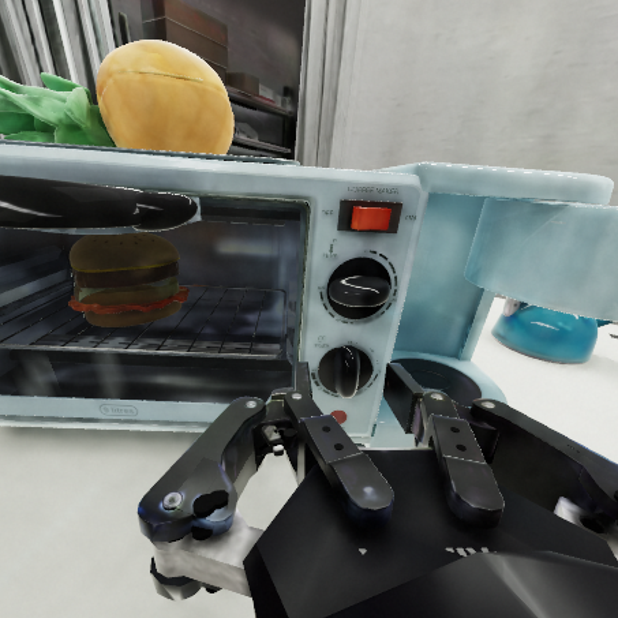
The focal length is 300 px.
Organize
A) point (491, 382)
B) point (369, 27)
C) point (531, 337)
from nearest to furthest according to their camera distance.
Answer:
point (491, 382) → point (531, 337) → point (369, 27)

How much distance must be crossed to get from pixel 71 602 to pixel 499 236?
312mm

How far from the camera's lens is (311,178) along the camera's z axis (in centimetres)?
15.4

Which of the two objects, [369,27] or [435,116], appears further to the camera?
[369,27]

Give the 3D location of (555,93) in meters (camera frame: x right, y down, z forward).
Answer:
(0.584, -0.494, 0.799)

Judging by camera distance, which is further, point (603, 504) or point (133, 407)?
point (133, 407)

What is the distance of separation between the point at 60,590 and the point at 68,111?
27.5 centimetres

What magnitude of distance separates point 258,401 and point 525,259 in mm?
174

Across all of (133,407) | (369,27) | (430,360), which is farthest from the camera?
(369,27)

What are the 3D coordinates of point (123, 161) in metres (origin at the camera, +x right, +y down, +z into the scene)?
(-0.087, -0.066, 0.146)

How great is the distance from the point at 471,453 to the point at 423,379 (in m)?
0.201

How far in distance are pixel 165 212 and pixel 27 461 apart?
0.223m

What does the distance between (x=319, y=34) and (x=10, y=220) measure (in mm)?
1331

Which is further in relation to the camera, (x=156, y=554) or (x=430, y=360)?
(x=430, y=360)

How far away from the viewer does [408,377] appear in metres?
0.147

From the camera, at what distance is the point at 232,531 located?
67mm

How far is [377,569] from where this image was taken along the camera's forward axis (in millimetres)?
54

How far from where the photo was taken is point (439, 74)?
94.5 cm

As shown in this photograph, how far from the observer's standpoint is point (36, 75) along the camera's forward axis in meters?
1.383

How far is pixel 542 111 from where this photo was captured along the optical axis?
0.819 m

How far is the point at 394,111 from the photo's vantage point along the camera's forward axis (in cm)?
104.1

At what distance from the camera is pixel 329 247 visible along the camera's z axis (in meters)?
0.165

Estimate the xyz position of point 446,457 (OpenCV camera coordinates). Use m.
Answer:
(0.038, 0.042, 0.079)
